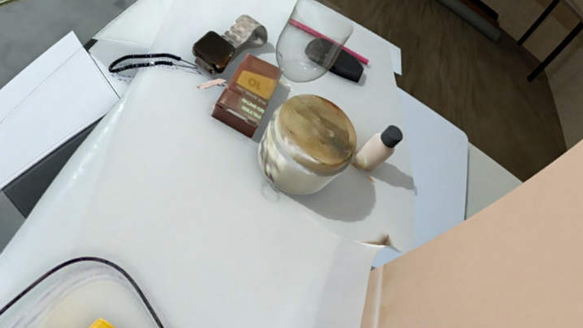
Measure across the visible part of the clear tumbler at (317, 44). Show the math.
Physical size ≈ 5.6 cm
Opposite edges: (283, 27), (337, 55)
Apparent size = √((337 − 283)² + (55 − 27)²) = 61 px
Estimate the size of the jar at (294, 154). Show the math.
Physical size ≈ 8.1 cm
Opposite edges: (269, 180), (340, 109)
Apparent size = √((340 − 269)² + (180 − 109)²) = 100 px
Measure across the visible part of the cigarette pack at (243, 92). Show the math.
Physical size ≈ 4.0 cm
Opposite edges: (227, 84), (268, 104)
Apparent size = √((268 − 227)² + (104 − 84)²) = 46 px
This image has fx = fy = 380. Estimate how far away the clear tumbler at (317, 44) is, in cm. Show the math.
Depth = focal length × physical size ÷ apparent size = 380 × 5.6 ÷ 61 = 34.9 cm
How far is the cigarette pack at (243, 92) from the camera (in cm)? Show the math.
Depth = focal length × physical size ÷ apparent size = 380 × 4.0 ÷ 46 = 33.0 cm
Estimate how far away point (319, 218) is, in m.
0.296
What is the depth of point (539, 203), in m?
0.131
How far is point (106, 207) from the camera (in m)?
0.252
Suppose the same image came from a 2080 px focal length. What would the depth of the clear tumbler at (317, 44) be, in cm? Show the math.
Depth = focal length × physical size ÷ apparent size = 2080 × 5.6 ÷ 61 = 191.0 cm
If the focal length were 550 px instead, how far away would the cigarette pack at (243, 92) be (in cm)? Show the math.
Depth = focal length × physical size ÷ apparent size = 550 × 4.0 ÷ 46 = 47.8 cm
